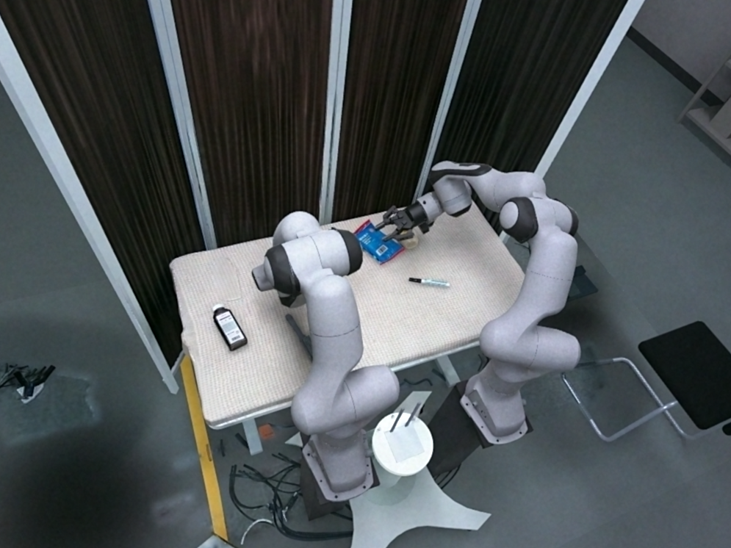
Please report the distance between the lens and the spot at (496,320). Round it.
about 1.3 m
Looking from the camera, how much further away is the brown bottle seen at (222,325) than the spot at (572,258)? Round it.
about 0.4 m
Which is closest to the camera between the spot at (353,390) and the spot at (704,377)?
the spot at (353,390)
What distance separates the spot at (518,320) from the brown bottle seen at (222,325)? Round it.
about 0.9 m
